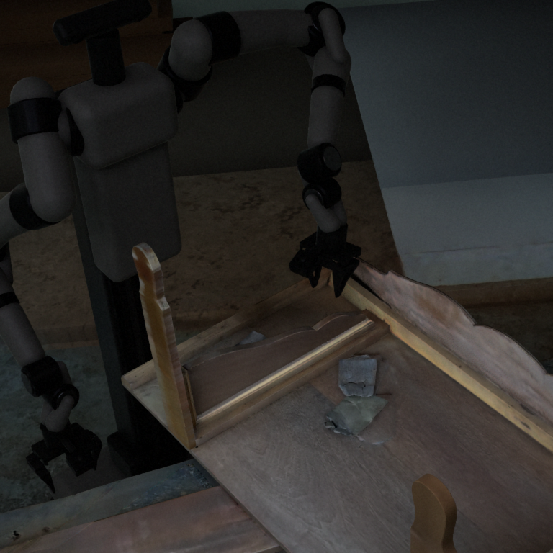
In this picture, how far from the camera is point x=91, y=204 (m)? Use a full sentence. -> The camera sees point x=91, y=204 at a depth of 2.02 m.
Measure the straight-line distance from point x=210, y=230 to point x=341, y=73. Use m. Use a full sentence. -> distance from point x=210, y=230 to point x=341, y=73 is roughly 1.73 m
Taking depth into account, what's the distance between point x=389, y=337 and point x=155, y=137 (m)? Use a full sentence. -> Taking depth into account, point x=389, y=337 and point x=155, y=137 are 0.59 m apart.
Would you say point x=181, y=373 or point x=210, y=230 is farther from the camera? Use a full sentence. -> Between point x=210, y=230 and point x=181, y=373, the one that lies farther from the camera is point x=210, y=230.
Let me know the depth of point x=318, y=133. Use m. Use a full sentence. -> Point x=318, y=133 sits 1.94 m from the camera.
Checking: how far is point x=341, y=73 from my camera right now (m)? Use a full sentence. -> The camera is separated from point x=341, y=73 by 1.99 m.
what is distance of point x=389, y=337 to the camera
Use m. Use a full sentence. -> In this image, the depth of point x=389, y=337 is roughly 2.09 m.
